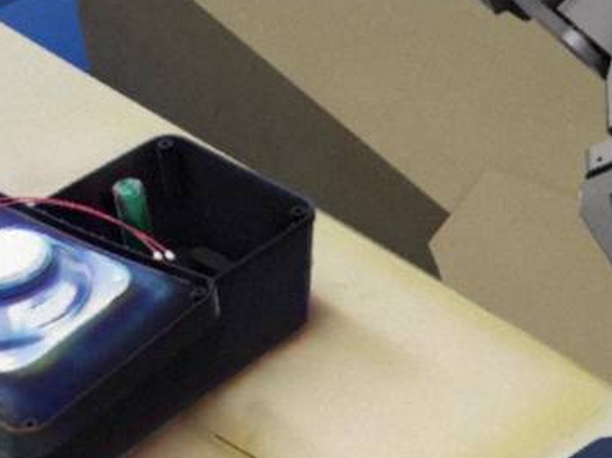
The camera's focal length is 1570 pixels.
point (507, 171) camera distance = 66.9 inches
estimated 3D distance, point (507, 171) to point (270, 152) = 16.9 inches
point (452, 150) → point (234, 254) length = 30.3 inches
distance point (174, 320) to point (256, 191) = 6.0 inches
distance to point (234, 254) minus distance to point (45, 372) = 8.5 inches
